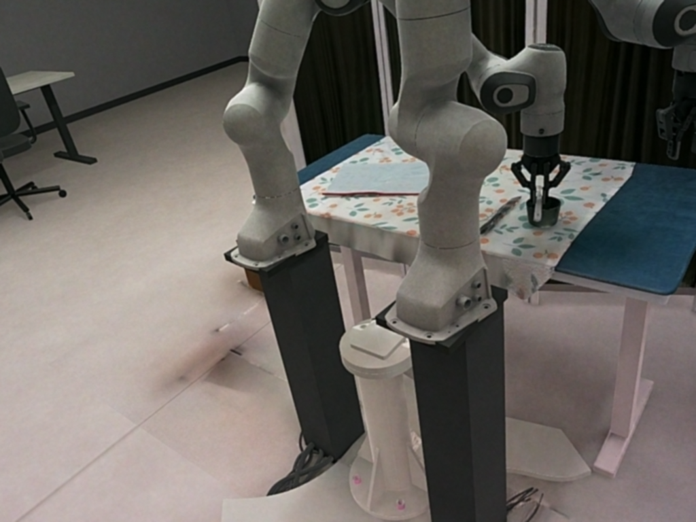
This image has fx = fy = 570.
Operator: The zip bag at pixel (397, 179) — depth in m? Leave out the unit.
Robot: 1.68
Operator: point (462, 83) or point (275, 64) nearer to camera
Robot: point (275, 64)
Operator: Depth to point (508, 244), please. (in m) Leave out the unit.
Robot: 1.28
Operator: Give me the range from the camera to point (588, 211). (in m) Leave out the unit.
Robot: 1.36
Operator: How far does the camera sit from point (499, 107) in m? Leave out the unit.
Robot: 1.16
Operator: Compare point (431, 504) with point (375, 132): which one is closer to the camera?
Robot: point (431, 504)
